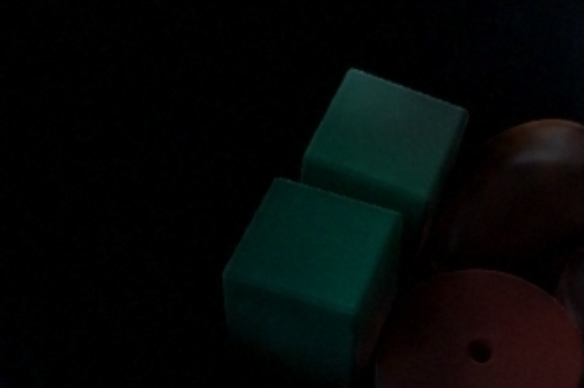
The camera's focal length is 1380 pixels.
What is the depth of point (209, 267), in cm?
27.3
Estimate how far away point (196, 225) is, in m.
0.277
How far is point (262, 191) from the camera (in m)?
0.285
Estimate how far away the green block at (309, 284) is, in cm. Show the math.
Real size ~ 3.4 cm
Edge pixels: (282, 371), (338, 195)
Size in pixels = sqrt((338 - 282)**2 + (371 - 195)**2) = 185 px
Distance from the camera = focal length * real size / size in pixels = 1380 * 3.4 / 185 = 25.4 cm
